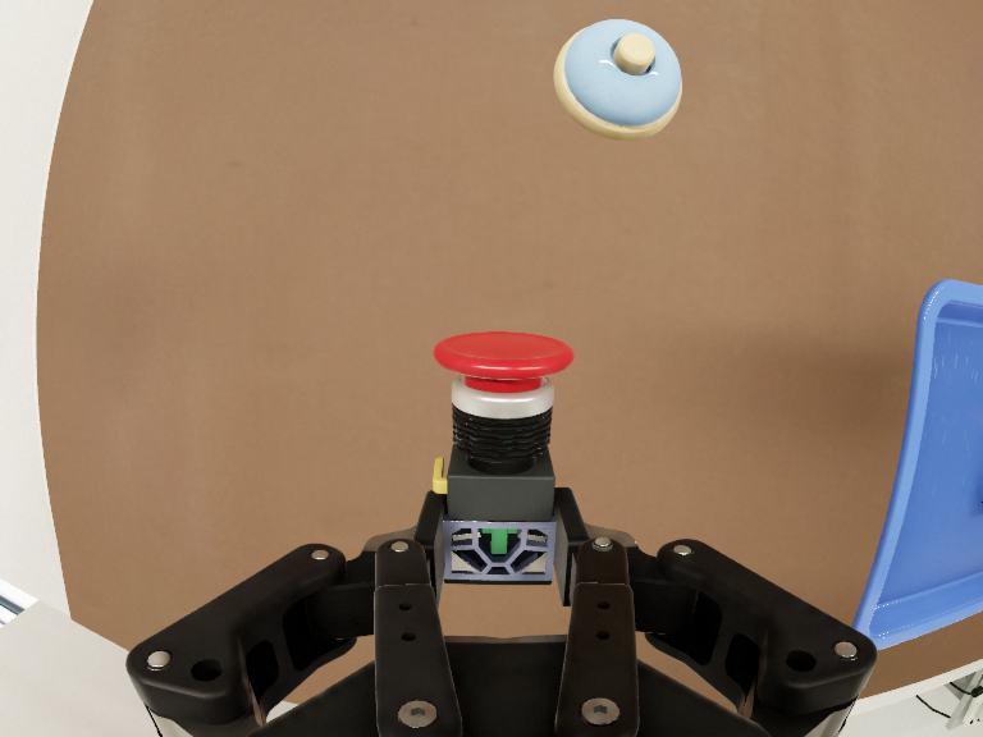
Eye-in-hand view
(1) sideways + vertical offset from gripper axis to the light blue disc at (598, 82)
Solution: right 4.7 cm and up 17.1 cm
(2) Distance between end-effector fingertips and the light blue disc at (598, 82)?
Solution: ~19.1 cm
